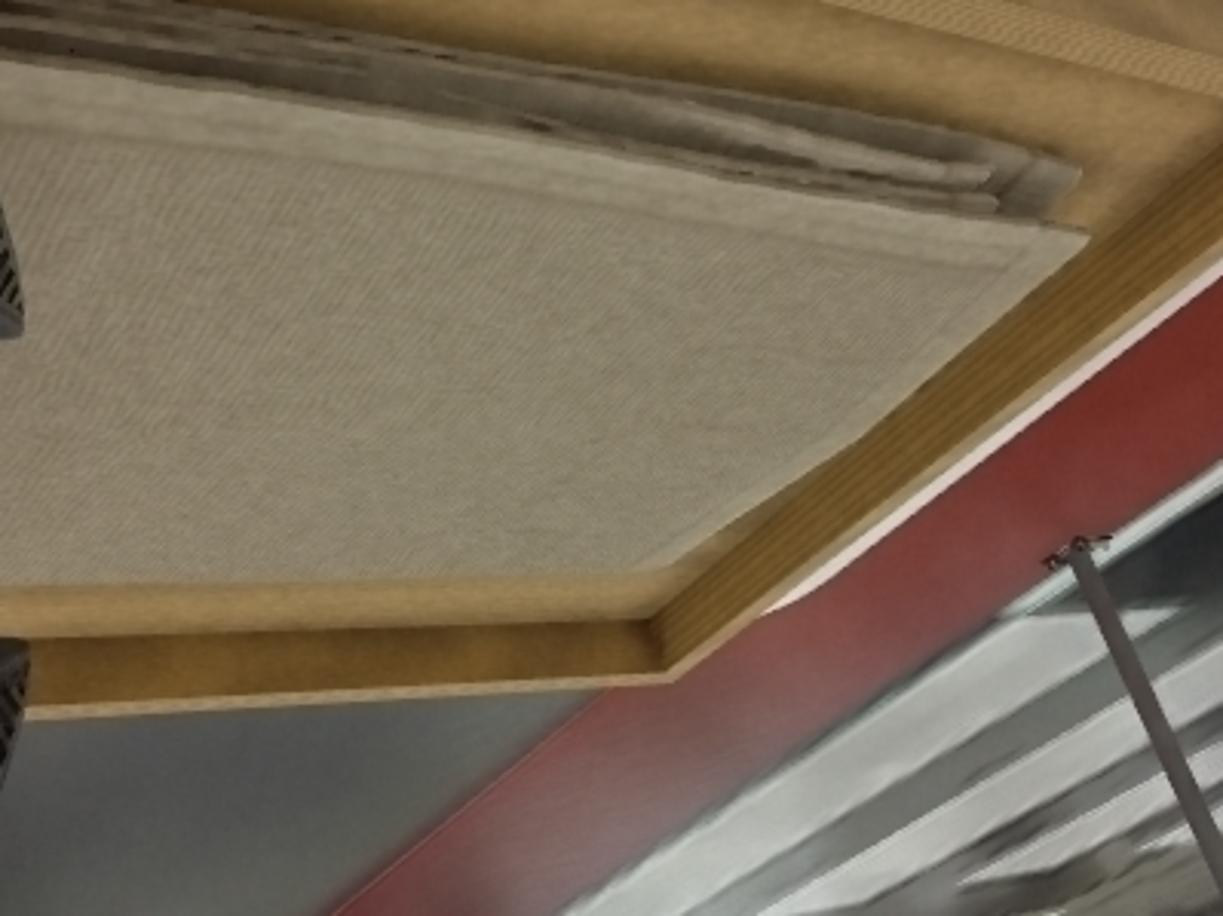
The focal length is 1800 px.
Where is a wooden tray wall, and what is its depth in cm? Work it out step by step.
Location: (1092, 286)
Endpoints: (965, 356), (1014, 419)
Size in the image = sqrt((1014 - 965)**2 + (419 - 356)**2) = 80 px
Actual size ~ 1.9 cm
Distance = focal length * actual size / size in the image = 1800 * 1.9 / 80 = 42.8 cm
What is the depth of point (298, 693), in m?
0.446
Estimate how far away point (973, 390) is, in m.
0.423
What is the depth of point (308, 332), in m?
0.299
